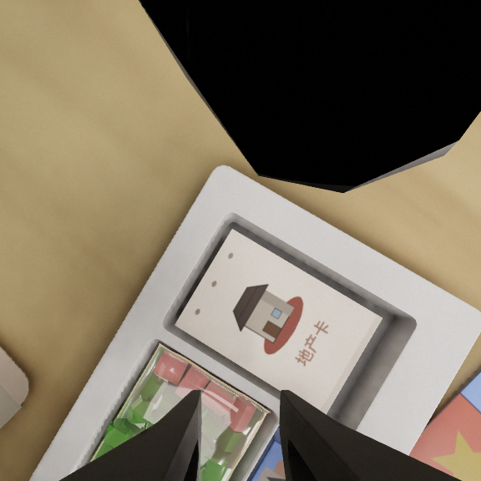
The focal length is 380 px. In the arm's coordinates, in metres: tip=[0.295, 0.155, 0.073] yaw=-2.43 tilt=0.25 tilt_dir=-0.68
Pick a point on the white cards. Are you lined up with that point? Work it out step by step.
White cards: at (241, 323)
Going straight down, the gripper lands at: (240, 385)
Error right in the picture ≈ 0.000 m
Error up in the picture ≈ 0.023 m
Picture right, in the arm's axes = (cos(yaw), sin(yaw)) = (cos(-2.43), sin(-2.43)) = (-0.757, -0.653)
Picture up, in the arm's axes = (-sin(yaw), cos(yaw)) = (0.653, -0.757)
Move = error right × picture right + error up × picture up = 0.000 × (-0.757, -0.653) + 0.023 × (0.653, -0.757) = (0.015, -0.017) m
New position = tip + move = (0.295, 0.155) + (0.015, -0.017) = (0.310, 0.138) m
Distance to move = √(0.015² + (-0.017)²) = 0.023 m
Lined up (within 0.02 m)? 0.023 ≥ 0.02, so no
